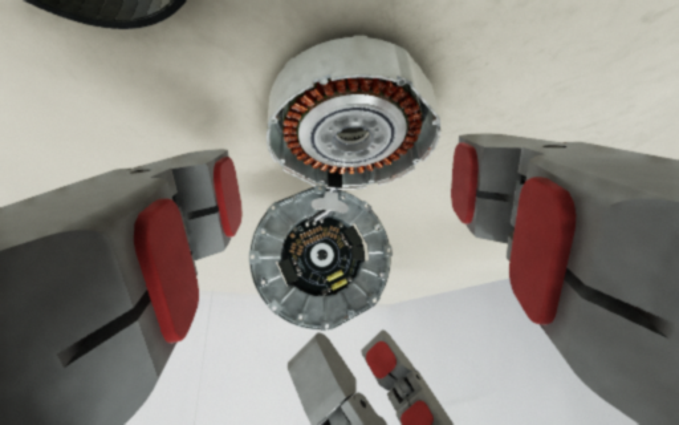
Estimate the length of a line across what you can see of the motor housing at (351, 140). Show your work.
Physical span ≈ 16.2 cm
Edge pixels: (327, 330), (365, 36)
Apparent span = √((365 − 327)² + (330 − 36)²) = 296 px
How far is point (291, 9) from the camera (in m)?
0.129
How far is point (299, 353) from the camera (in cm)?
23.2
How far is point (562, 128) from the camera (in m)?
0.208
